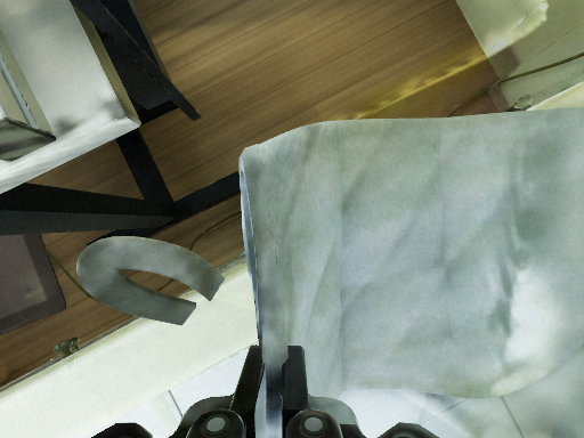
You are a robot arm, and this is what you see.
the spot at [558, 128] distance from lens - 0.208 meters
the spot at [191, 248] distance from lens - 1.133 meters
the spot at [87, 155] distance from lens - 1.155 meters
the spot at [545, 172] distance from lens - 0.212 meters
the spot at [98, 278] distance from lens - 0.077 meters
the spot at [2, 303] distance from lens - 1.136 meters
